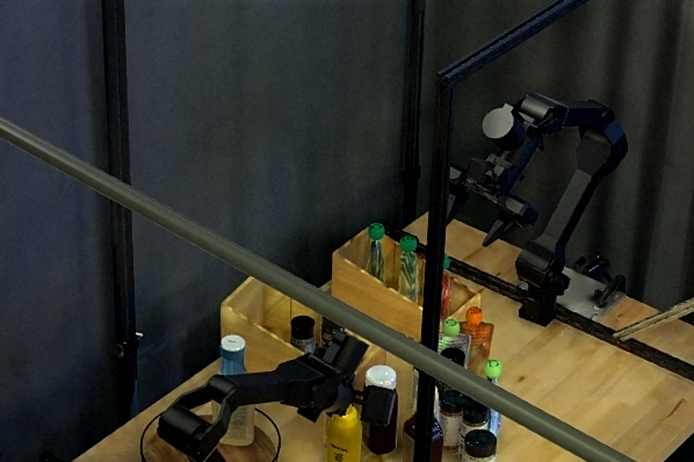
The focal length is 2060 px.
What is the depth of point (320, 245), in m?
4.298
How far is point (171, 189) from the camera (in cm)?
379.4
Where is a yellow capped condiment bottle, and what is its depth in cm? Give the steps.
Location: (347, 441)
Opposite edges: (326, 448), (360, 448)
Size in the image = 360 − 326 = 34 px
Physical size ≈ 6.1 cm
Distance = focal length × physical size / size in the image = 2060 × 6.1 / 34 = 369.6 cm
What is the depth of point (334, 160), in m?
4.215
